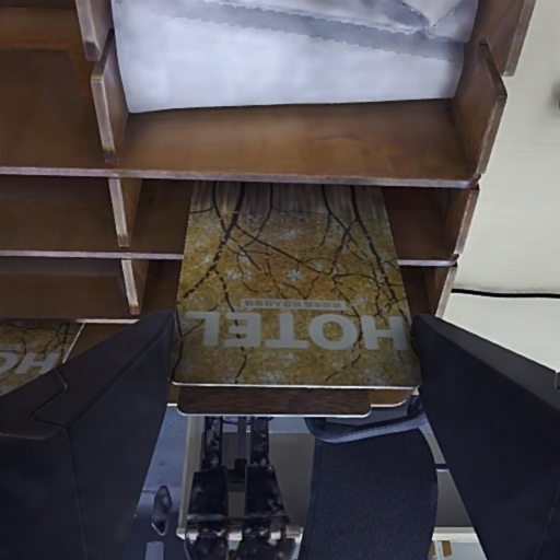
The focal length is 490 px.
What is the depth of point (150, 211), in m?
0.152
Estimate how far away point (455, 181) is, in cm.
13.3
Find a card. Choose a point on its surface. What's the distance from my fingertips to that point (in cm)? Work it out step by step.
Where the fingertips would meet: at (288, 335), depth ≈ 11.2 cm
Card: at (252, 267), depth ≈ 12.1 cm
Ahead = object depth - fingertip depth = 12.1 - 11.2 = 0.9 cm
Right of the fingertips ≈ -0.9 cm
Down from the fingertips ≈ -1.6 cm
Straight-line distance = sqrt(ahead^2 + right^2 + down^2) = sqrt(0.9^2 + (-0.9)^2 + (-1.6)^2) = 2.0 cm
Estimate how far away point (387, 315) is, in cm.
11.4
